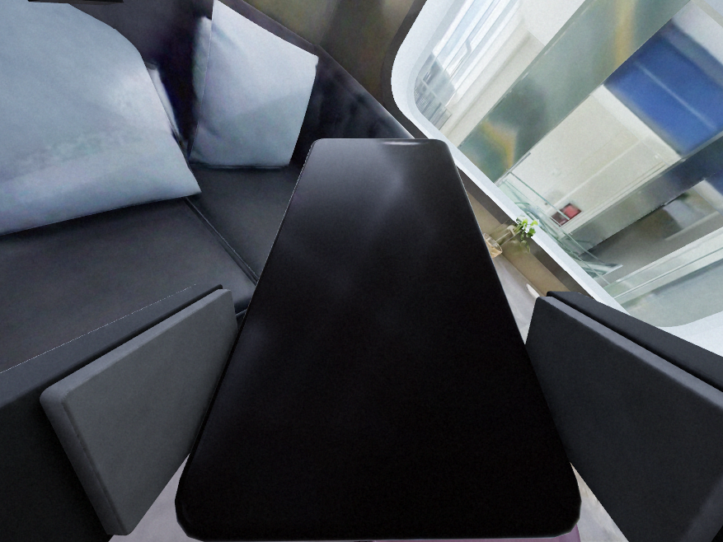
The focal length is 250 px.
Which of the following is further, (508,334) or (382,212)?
(382,212)

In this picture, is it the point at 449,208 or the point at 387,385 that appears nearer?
the point at 387,385

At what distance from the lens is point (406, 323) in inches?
2.59

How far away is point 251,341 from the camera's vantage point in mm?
63

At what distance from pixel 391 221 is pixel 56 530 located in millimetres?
96

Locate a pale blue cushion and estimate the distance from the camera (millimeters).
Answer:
[244, 111], 745 millimeters

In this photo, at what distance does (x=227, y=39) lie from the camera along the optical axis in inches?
25.65

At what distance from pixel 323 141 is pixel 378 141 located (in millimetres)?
31

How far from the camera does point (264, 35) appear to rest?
710mm

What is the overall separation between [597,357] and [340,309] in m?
0.053

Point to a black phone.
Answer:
(368, 285)

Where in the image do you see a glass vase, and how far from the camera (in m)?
(509, 226), 0.999 m

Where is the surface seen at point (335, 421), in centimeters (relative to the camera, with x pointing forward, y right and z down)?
(5.1, -0.5, 3.1)

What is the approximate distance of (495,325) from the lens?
0.065m

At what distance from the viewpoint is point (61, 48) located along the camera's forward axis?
1.530 ft

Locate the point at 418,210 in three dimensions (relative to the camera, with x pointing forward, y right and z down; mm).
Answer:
(99, 23, -23)

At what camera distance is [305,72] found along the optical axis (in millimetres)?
845

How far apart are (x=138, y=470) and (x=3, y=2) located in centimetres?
80.0

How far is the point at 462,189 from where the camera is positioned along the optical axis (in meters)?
0.109
